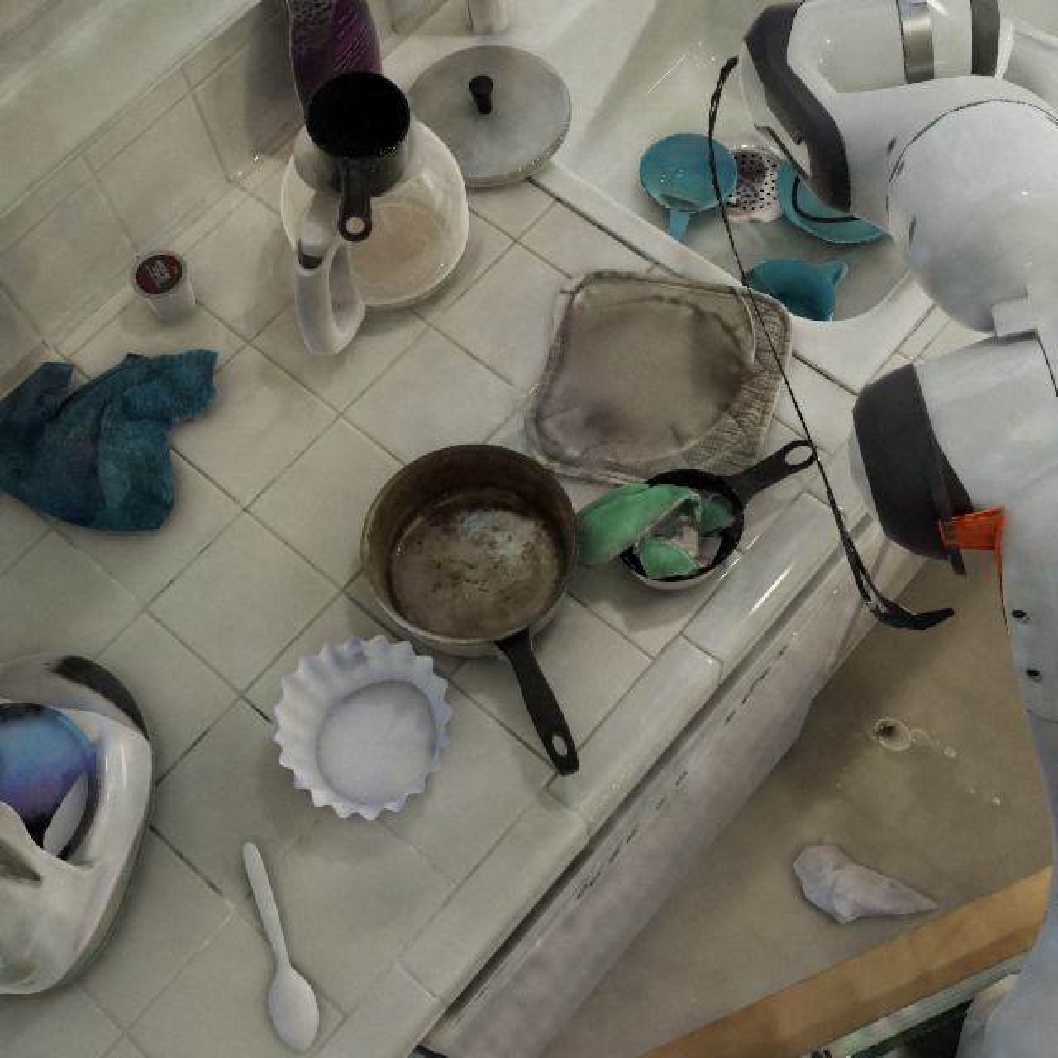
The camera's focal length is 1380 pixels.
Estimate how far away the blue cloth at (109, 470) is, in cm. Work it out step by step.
Physical size ~ 13.7 cm
Endpoints: (109, 369), (109, 530)
Size in the image = 530 - 369 = 161 px
Depth = focal length * physical size / size in the image = 1380 * 13.7 / 161 = 117.4 cm
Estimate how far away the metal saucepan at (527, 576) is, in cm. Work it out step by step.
Physical size ~ 13.4 cm
Endpoints: (456, 654), (577, 522)
Size in the image = sqrt((577 - 456)**2 + (654 - 522)**2) = 179 px
Depth = focal length * physical size / size in the image = 1380 * 13.4 / 179 = 103.3 cm
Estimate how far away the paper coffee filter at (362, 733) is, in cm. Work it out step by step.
Physical size ~ 12.4 cm
Endpoints: (362, 640), (362, 814)
Size in the image = 814 - 640 = 174 px
Depth = focal length * physical size / size in the image = 1380 * 12.4 / 174 = 98.3 cm
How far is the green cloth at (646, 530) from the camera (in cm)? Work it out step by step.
Physical size ~ 11.1 cm
Endpoints: (578, 527), (718, 534)
Size in the image = sqrt((718 - 578)**2 + (534 - 527)**2) = 140 px
Depth = focal length * physical size / size in the image = 1380 * 11.1 / 140 = 109.4 cm
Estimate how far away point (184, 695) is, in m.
1.056
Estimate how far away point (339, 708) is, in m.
1.040
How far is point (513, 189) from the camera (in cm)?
122.9
